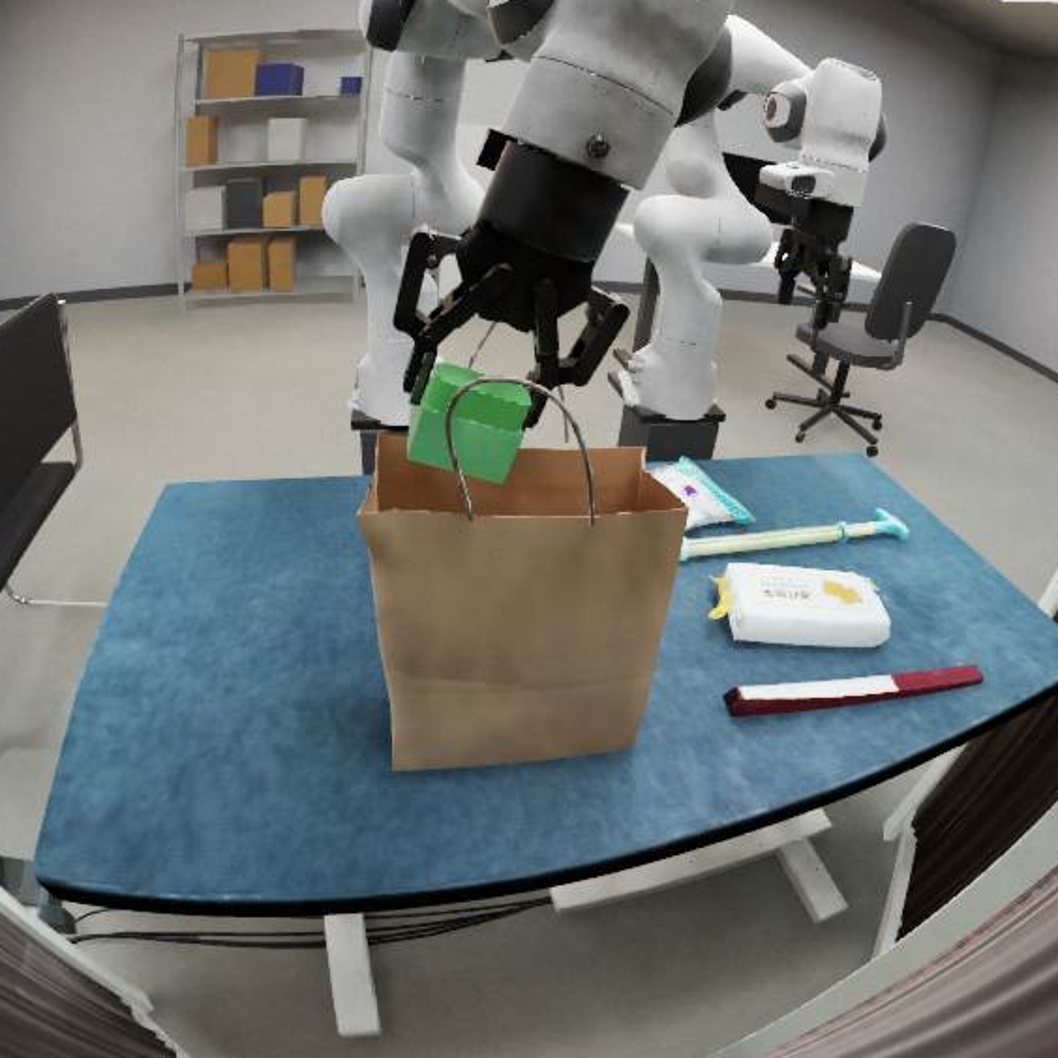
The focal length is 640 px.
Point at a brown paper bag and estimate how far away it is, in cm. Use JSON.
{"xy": [507, 616], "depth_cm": 41.2}
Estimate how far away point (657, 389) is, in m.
1.14
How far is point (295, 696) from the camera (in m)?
0.51
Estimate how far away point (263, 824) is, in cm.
39.0
